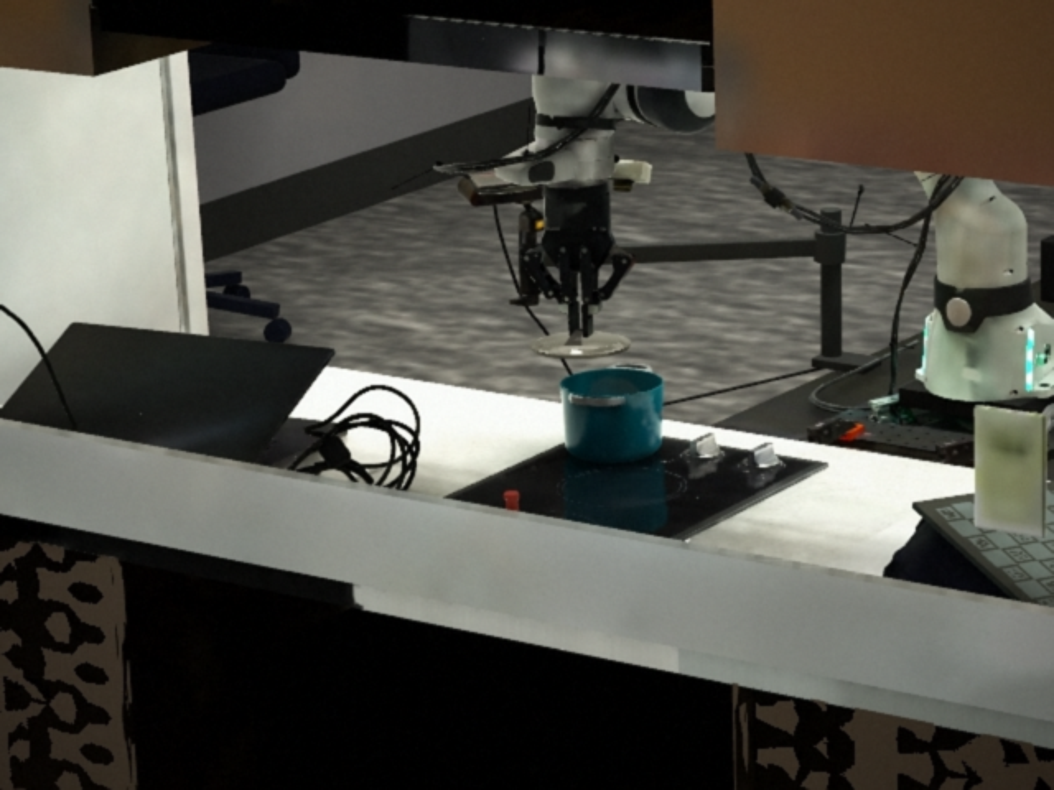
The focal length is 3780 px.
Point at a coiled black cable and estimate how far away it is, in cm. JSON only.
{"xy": [341, 456], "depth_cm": 409.1}
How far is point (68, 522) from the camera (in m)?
4.036
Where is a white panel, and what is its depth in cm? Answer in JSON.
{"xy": [185, 254], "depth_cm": 486.4}
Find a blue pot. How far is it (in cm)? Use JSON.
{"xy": [623, 412], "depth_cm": 414.1}
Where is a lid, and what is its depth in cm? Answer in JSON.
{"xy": [562, 341], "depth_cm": 422.1}
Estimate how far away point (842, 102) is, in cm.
335.4
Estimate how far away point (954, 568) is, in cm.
359.2
